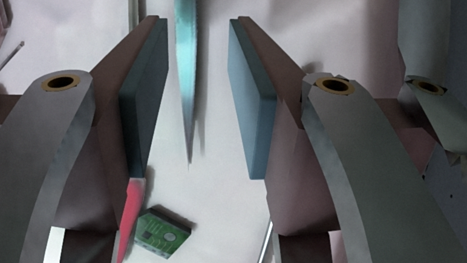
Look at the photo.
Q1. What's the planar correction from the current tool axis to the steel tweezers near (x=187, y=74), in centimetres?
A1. Left 0.4 centimeters / down 1.6 centimeters

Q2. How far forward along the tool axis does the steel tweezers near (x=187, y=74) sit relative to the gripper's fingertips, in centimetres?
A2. 1.1 centimeters

